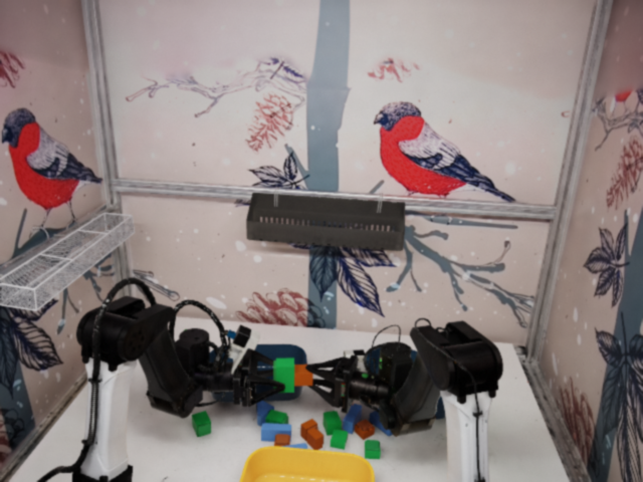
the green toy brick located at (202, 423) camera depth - 116.9 centimeters
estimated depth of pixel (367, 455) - 112.9 centimeters
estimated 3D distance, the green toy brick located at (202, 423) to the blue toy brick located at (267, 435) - 14.4 centimeters
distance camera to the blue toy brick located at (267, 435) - 116.3 centimeters
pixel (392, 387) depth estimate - 102.0 centimeters
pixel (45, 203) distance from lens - 123.9 centimeters
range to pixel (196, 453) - 113.0 centimeters
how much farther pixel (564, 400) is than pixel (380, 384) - 26.0 centimeters
